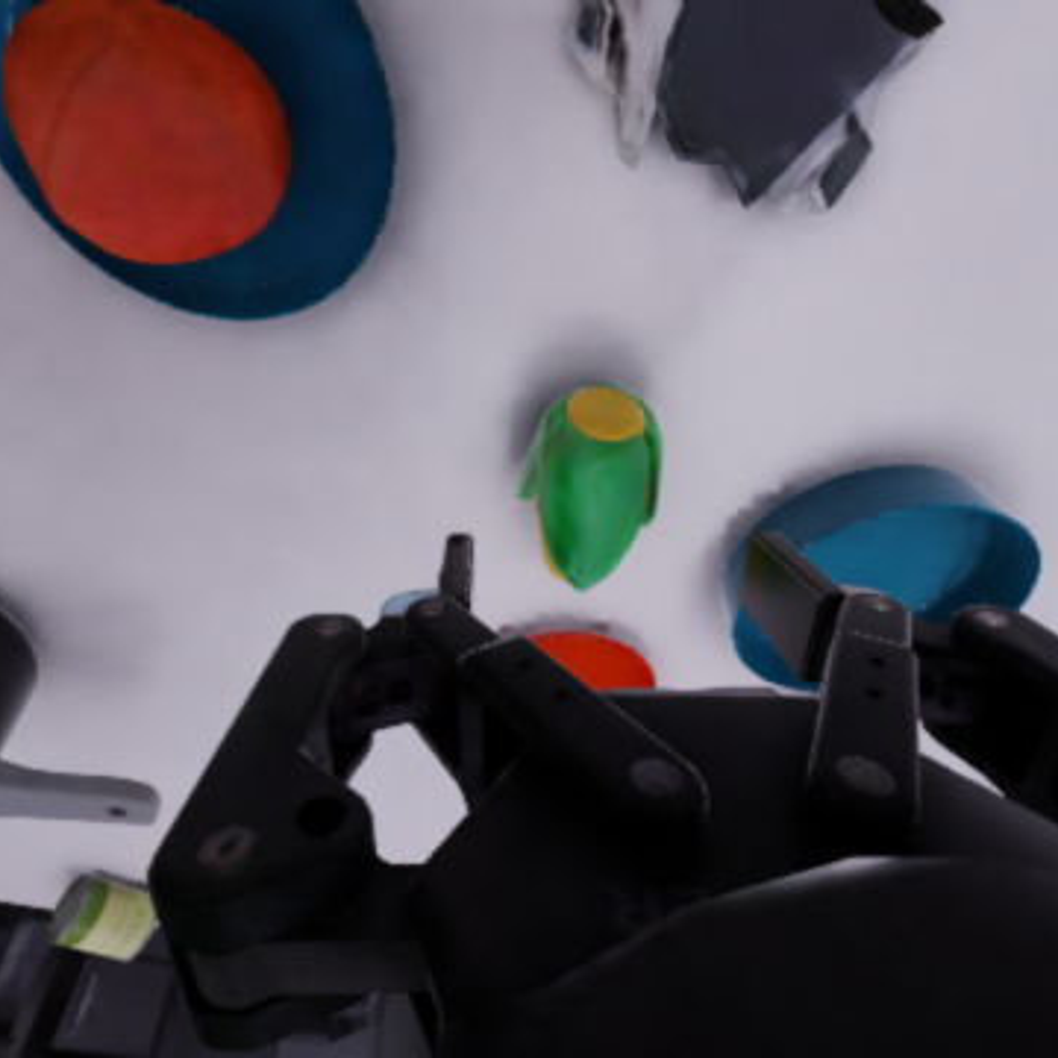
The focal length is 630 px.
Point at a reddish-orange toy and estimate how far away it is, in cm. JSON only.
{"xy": [157, 157], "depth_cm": 12.4}
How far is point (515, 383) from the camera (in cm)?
21.3
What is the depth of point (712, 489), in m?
0.245
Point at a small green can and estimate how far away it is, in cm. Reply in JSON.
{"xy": [104, 903], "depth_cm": 46.7}
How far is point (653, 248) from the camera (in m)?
0.185
